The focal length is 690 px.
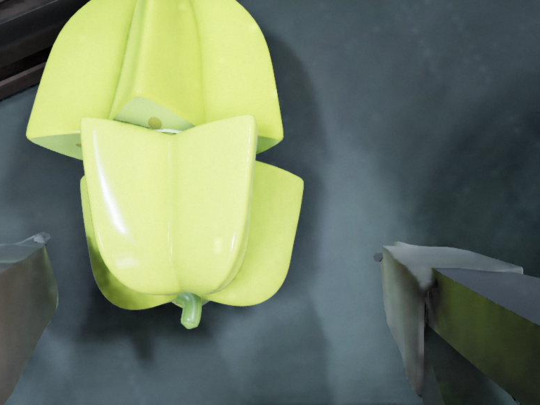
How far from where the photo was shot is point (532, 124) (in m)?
0.187

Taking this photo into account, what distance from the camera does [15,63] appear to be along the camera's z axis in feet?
0.568

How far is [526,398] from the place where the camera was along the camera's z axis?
0.244 feet

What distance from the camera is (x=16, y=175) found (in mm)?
168

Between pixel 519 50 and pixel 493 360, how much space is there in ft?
0.443

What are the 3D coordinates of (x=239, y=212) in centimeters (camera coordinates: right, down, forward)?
(-0.5, 0.2, 12.1)

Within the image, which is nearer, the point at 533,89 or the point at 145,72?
the point at 145,72

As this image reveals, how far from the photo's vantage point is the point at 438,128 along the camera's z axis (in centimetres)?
18.4

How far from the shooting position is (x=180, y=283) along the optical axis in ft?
0.420

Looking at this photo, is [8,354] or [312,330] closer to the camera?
[8,354]

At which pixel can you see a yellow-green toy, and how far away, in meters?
[154, 238], 0.125 meters

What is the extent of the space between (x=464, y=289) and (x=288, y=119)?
0.097 m

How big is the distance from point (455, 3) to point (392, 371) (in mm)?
106

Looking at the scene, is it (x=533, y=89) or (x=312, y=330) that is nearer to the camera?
(x=312, y=330)

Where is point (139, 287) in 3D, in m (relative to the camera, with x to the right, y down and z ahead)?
(-0.024, 0.015, 0.125)

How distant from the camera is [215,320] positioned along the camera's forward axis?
161 millimetres

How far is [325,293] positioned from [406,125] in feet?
0.168

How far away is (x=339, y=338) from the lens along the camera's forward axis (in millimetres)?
163
